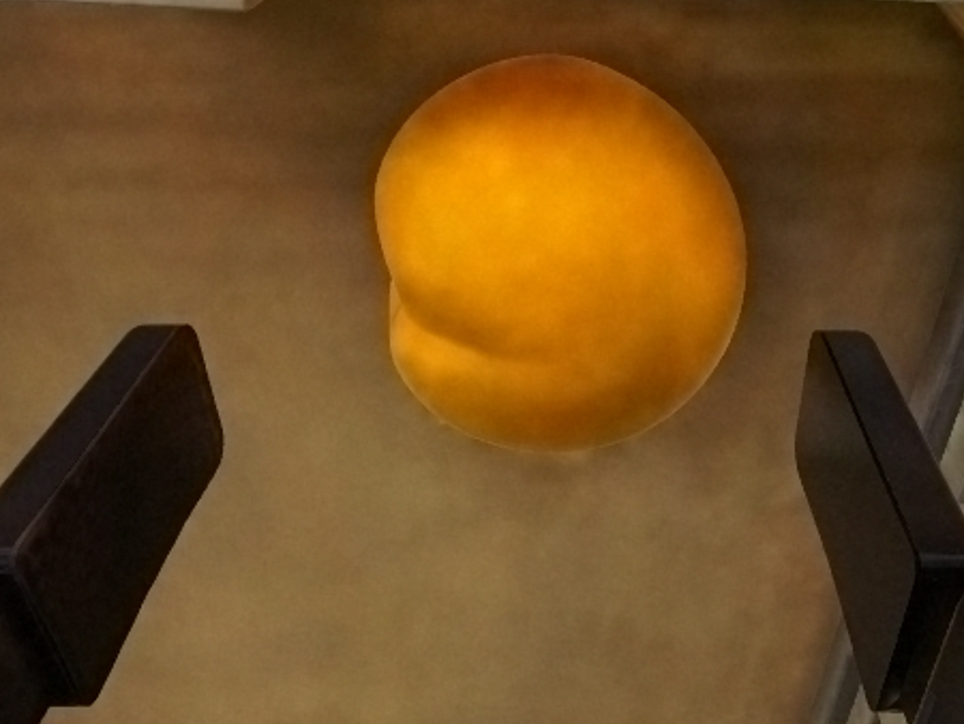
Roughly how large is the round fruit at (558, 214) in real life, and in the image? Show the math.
Physical span: about 5.7 cm
Edges: (540, 56), (585, 449)
Span in pixels = sqrt((585 - 540)^2 + (449 - 56)^2) = 396 px
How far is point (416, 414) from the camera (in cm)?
19.0
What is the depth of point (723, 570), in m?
0.22
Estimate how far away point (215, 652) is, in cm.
23.4
